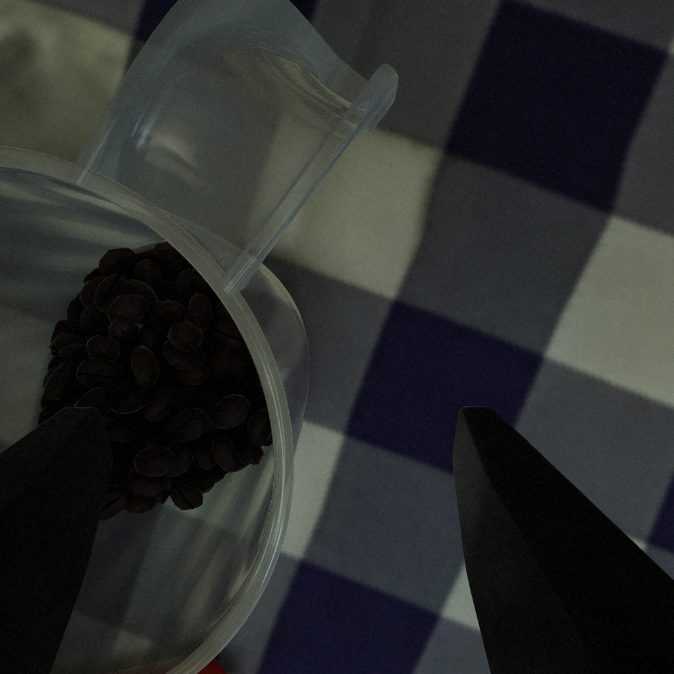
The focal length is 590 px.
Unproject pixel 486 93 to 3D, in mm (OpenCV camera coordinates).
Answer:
(38, -62, 150)

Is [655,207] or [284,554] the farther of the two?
[284,554]

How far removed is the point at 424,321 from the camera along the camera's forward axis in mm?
160

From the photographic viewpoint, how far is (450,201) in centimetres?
15.5

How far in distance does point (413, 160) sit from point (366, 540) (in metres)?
0.105

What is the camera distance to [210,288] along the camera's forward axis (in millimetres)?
145

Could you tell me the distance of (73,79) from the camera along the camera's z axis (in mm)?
159

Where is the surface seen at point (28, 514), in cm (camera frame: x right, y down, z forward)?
(-3.2, 1.8, 6.1)

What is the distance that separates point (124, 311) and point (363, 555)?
0.095 m

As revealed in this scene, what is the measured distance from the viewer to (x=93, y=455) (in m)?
0.076

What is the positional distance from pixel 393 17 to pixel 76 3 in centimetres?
8.3

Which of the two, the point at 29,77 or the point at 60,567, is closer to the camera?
the point at 60,567

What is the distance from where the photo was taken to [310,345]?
0.163 metres

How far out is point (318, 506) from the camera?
169mm

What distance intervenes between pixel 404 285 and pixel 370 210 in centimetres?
2.2

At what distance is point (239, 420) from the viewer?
0.448 ft

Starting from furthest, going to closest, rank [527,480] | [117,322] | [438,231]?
[438,231]
[117,322]
[527,480]
